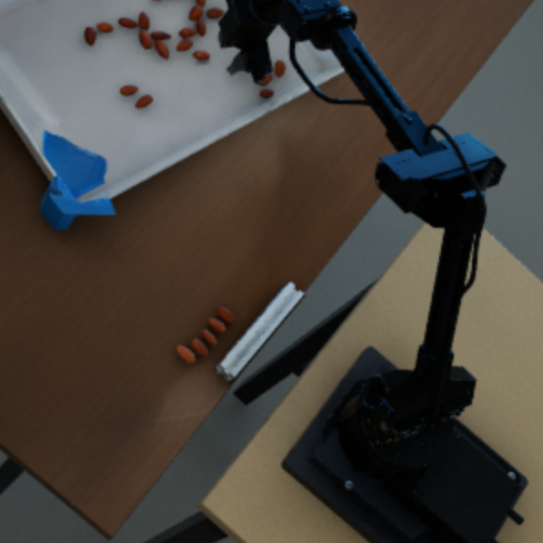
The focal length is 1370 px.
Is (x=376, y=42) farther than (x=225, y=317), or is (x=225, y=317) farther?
(x=376, y=42)

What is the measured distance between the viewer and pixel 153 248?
1384mm

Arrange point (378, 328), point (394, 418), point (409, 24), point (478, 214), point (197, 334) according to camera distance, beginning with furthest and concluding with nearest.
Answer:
point (409, 24) → point (378, 328) → point (197, 334) → point (394, 418) → point (478, 214)

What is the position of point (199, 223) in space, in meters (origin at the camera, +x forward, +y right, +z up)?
(1.412, -0.074, 0.050)

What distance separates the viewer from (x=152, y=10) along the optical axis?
1.47 metres

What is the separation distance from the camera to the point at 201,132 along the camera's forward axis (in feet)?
4.75

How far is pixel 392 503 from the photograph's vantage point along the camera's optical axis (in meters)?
1.39

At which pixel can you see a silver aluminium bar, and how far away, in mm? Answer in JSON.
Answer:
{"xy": [248, 348], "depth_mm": 1369}

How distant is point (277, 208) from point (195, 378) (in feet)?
0.70

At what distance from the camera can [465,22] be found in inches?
64.24

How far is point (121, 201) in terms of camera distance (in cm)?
138.8

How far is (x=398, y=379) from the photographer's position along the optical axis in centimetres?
136.0

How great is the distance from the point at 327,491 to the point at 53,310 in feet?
1.08

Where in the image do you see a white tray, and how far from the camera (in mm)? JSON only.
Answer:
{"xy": [44, 30], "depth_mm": 1419}

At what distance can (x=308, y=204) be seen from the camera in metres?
1.47

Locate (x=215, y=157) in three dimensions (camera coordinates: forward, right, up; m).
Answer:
(1.445, -0.058, 0.120)

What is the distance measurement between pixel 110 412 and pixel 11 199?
0.758 ft

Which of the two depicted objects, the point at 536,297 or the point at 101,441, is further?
the point at 536,297

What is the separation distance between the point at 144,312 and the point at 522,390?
1.483 feet
